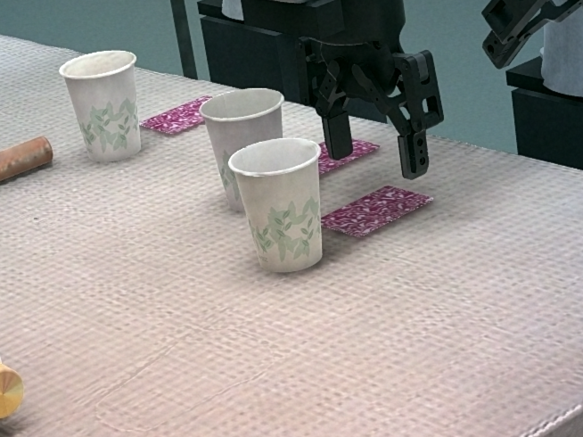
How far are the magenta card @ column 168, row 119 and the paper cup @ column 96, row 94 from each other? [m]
That's roughly 0.13 metres.
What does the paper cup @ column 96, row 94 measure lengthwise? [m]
Somewhere around 0.11 metres.
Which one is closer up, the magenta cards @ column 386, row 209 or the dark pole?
Going with the magenta cards.
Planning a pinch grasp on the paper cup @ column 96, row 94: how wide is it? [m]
Probably around 0.06 metres.
